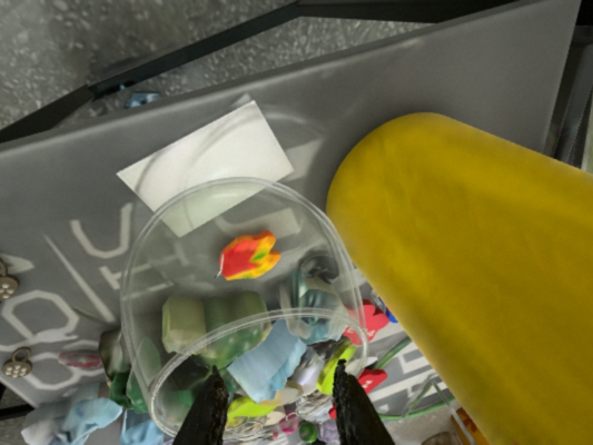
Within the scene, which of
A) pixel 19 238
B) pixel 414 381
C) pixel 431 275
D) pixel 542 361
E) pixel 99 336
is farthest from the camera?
pixel 414 381

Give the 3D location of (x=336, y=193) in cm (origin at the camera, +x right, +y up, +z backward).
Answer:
(1.8, 1.4, -16.1)

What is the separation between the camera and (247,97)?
0.14 m

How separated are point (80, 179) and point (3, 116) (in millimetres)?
427

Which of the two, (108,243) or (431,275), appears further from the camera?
(108,243)

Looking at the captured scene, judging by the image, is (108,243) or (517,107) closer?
(108,243)

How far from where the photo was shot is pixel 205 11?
16.93 inches

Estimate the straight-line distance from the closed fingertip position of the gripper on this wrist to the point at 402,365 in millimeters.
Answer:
216

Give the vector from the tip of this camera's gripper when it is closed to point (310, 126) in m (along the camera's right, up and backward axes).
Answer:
(0.011, 0.092, -0.041)

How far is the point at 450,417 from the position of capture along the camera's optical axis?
4.800 ft

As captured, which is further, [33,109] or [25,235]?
[33,109]

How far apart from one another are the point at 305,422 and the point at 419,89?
0.878 feet

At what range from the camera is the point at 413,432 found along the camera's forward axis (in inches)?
56.62

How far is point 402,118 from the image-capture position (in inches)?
6.16

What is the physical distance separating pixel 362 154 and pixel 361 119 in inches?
0.66

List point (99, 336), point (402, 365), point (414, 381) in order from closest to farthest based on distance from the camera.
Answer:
point (99, 336)
point (402, 365)
point (414, 381)

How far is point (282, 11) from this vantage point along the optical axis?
0.44 m

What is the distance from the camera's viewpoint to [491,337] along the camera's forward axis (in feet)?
0.30

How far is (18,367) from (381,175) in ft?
0.65

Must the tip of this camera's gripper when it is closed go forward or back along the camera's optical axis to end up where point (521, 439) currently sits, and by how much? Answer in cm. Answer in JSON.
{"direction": "back", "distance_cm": 2.6}

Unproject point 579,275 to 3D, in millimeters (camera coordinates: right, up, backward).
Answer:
(63, -12, -82)

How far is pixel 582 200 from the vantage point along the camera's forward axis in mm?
95

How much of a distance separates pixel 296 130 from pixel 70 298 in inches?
5.22

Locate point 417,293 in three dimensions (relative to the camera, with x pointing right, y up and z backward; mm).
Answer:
(39, -23, -113)

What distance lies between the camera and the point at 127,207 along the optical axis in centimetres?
14.4

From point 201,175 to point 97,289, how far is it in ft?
0.26

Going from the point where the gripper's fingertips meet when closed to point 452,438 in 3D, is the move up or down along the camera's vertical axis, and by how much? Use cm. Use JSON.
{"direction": "down", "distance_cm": 86.4}
